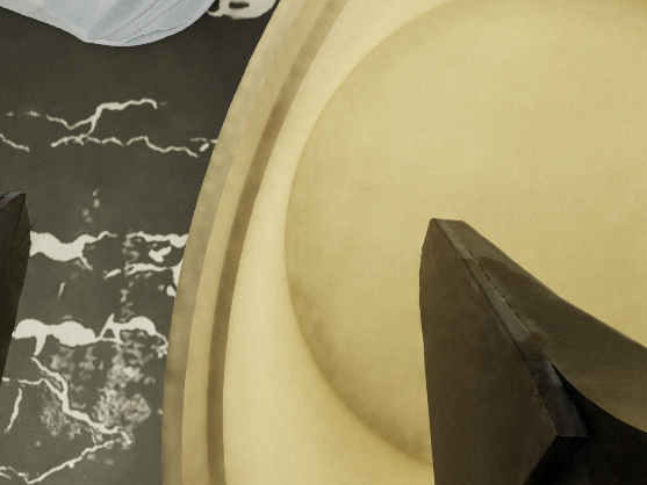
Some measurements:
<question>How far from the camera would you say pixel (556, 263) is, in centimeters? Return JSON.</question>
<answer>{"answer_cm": 38.1}</answer>
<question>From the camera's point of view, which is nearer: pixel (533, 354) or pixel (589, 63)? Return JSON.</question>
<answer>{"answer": "pixel (533, 354)"}</answer>
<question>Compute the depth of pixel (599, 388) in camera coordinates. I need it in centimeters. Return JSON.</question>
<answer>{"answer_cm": 8.7}</answer>
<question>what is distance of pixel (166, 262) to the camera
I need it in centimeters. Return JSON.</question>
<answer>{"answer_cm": 37.3}</answer>
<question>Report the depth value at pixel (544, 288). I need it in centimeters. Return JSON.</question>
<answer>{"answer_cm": 11.8}</answer>
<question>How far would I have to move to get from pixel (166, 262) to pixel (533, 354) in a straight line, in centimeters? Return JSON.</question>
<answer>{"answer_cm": 28.8}</answer>
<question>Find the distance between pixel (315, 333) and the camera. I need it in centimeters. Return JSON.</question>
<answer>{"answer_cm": 37.7}</answer>
